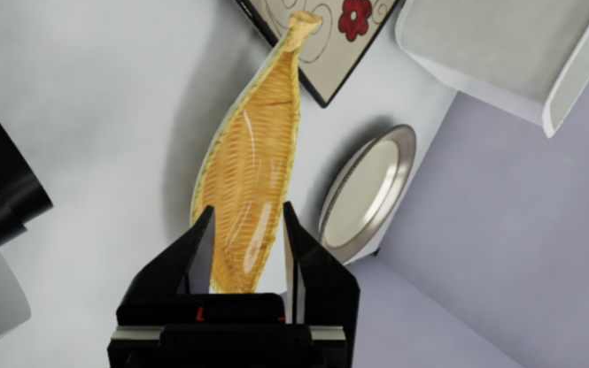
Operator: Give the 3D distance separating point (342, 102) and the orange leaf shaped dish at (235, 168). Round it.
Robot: ~16 cm
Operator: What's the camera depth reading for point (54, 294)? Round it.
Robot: ~25 cm
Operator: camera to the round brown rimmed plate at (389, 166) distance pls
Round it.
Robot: ~59 cm
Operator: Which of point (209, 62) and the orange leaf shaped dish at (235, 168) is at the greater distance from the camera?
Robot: The orange leaf shaped dish at (235, 168)
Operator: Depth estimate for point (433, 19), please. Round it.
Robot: ~38 cm
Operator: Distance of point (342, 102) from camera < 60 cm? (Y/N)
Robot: Y
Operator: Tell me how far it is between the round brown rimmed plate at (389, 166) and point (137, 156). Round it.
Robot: ~42 cm
